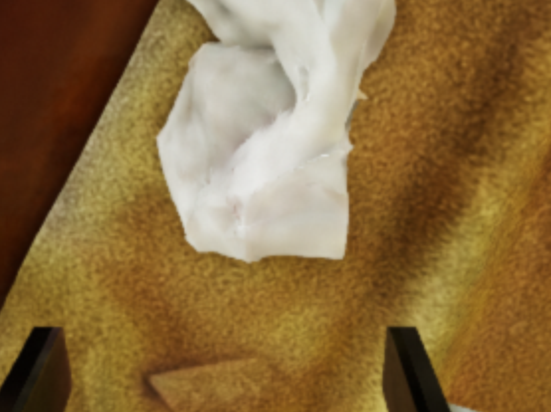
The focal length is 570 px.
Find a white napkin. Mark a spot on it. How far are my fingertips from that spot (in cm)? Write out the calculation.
Where the fingertips would meet: at (227, 324), depth ≈ 16.2 cm
White napkin: at (268, 151), depth ≈ 22.7 cm
Forward = object depth − fingertip depth = 22.7 − 16.2 = 6.5 cm
Right of the fingertips ≈ 1.4 cm
Down from the fingertips ≈ -5.0 cm
Distance = √(forward² + right² + down²) = √(6.5² + 1.4² + (-5.0)²) = 8.3 cm
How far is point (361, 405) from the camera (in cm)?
29.2
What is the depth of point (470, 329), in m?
0.285
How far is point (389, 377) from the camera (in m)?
0.145
